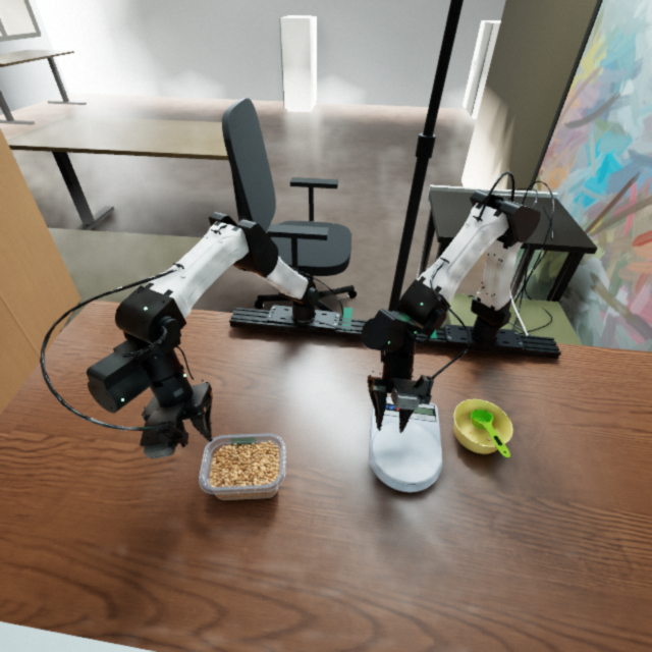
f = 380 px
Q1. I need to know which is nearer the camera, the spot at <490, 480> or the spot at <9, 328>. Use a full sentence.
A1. Comparing the spot at <490, 480> and the spot at <9, 328>, the smaller distance from the camera belongs to the spot at <490, 480>.

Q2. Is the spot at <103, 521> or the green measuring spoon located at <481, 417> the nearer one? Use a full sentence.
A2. Comparing how far the spot at <103, 521> and the green measuring spoon located at <481, 417> are from the camera, the nearer is the spot at <103, 521>.

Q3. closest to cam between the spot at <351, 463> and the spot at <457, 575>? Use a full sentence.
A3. The nearer to the camera, of the spot at <351, 463> and the spot at <457, 575>, is the spot at <457, 575>.

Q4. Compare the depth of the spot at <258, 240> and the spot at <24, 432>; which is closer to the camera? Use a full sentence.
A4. From the camera's viewpoint, the closer of the spot at <258, 240> and the spot at <24, 432> is the spot at <258, 240>.

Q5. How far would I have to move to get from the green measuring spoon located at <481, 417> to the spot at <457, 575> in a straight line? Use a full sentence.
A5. The segment joining the green measuring spoon located at <481, 417> and the spot at <457, 575> has a length of 337 millimeters.

